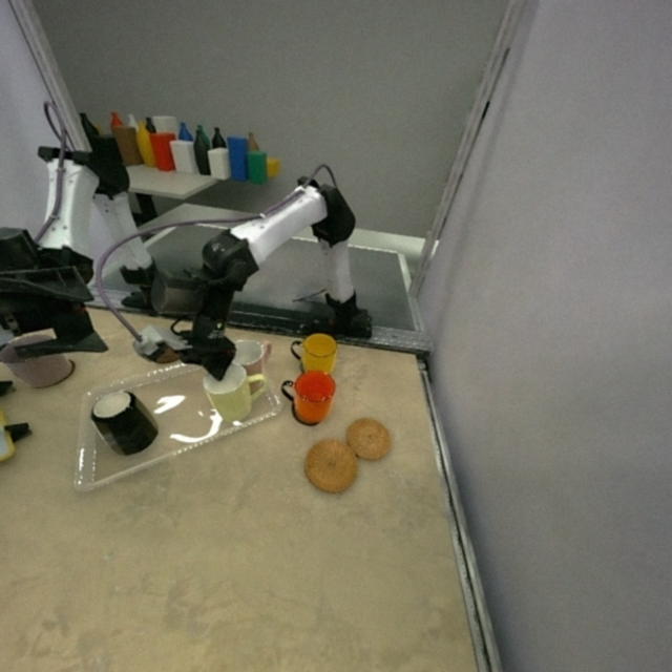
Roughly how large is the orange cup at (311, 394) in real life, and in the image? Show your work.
Actual size ≈ 11.4 cm
Opposite edges: (301, 373), (323, 418)
Size in the image = sqrt((323 - 301)^2 + (418 - 373)^2) = 50 px
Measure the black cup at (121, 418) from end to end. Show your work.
Actual size ≈ 13.0 cm
Opposite edges: (104, 395), (144, 449)
Size in the image = sqrt((144 - 104)^2 + (449 - 395)^2) = 67 px
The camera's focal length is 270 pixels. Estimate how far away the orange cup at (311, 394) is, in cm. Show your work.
Depth = focal length * actual size / size in the image = 270 * 11.4 / 50 = 61.6 cm
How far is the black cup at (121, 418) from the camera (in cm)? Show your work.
Depth = focal length * actual size / size in the image = 270 * 13.0 / 67 = 52.4 cm
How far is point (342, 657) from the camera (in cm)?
36.6
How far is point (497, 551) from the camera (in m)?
0.461
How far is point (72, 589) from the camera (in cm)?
38.5
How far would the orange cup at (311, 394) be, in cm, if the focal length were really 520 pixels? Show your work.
Depth = focal length * actual size / size in the image = 520 * 11.4 / 50 = 118.6 cm
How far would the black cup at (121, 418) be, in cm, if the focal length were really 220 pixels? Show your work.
Depth = focal length * actual size / size in the image = 220 * 13.0 / 67 = 42.7 cm
